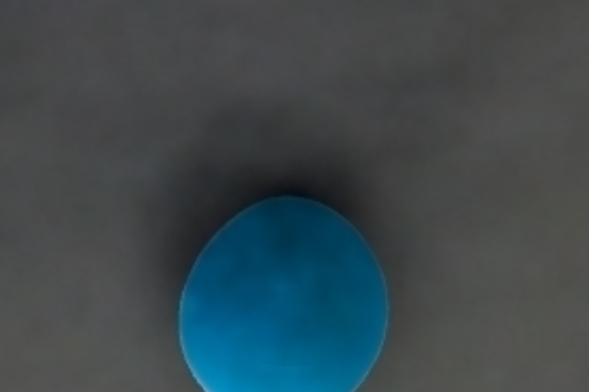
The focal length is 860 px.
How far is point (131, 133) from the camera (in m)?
0.143
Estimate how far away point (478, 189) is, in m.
0.143
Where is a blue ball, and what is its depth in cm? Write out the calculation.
Position in the image: (307, 320)
Endpoints: (205, 390), (360, 235)
Span in the image = sqrt((360 - 205)^2 + (390 - 235)^2) = 219 px
Real span ≈ 3.3 cm
Distance = focal length * real span / span in the image = 860 * 3.3 / 219 = 13.0 cm
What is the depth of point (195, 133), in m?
0.143
